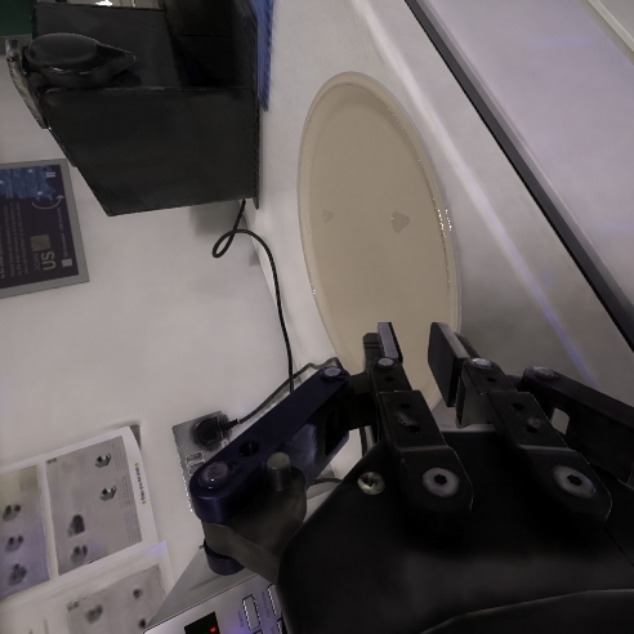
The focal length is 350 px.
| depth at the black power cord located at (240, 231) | 27.1 in |
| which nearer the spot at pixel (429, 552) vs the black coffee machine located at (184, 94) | the spot at pixel (429, 552) |
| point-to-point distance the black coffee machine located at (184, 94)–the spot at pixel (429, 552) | 20.8 in |
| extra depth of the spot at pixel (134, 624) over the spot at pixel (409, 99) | 12.8 in |
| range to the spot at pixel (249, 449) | 3.5 in |
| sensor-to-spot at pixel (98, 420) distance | 24.7 in |
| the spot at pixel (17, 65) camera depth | 15.5 in |
